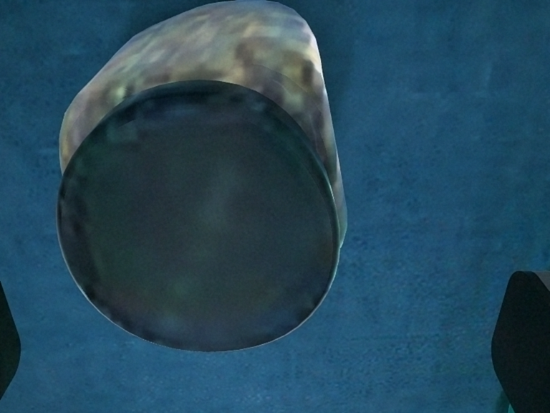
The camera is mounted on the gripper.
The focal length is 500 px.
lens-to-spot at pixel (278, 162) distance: 10 centimeters.
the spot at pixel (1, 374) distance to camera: 8 centimeters.
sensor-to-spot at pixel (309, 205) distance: 11 centimeters.
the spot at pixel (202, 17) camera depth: 16 centimeters.
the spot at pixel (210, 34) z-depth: 13 centimeters.
